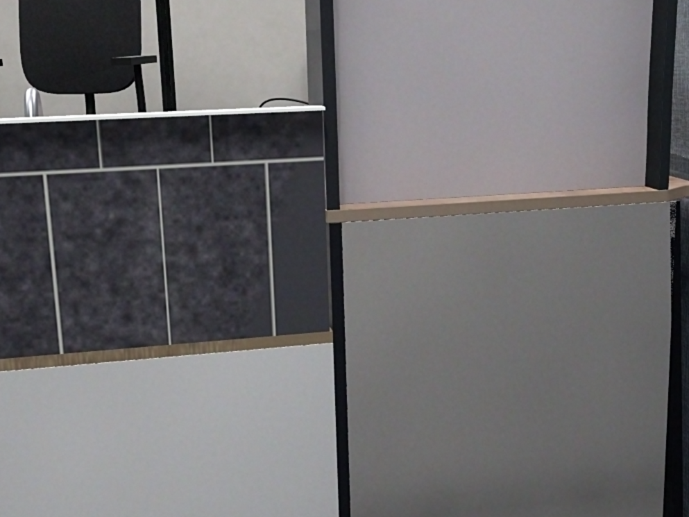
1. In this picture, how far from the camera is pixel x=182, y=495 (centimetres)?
Approximately 101.5 cm.
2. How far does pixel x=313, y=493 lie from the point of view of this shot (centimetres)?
Approximately 104.1 cm.
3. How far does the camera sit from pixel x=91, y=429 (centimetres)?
Approximately 98.4 cm.
